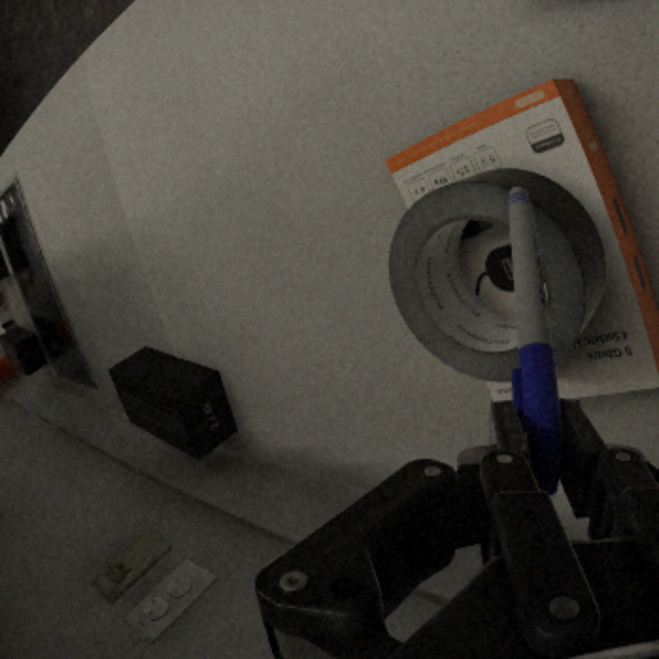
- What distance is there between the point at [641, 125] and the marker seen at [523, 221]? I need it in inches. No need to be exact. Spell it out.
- Six inches.
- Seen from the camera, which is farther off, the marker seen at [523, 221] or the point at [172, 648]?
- The point at [172, 648].
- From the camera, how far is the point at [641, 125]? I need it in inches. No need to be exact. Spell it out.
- Ten inches.
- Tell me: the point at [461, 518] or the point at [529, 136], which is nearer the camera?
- The point at [461, 518].
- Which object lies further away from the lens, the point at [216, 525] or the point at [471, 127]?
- The point at [216, 525].
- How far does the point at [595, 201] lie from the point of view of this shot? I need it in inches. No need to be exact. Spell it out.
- Ten inches.
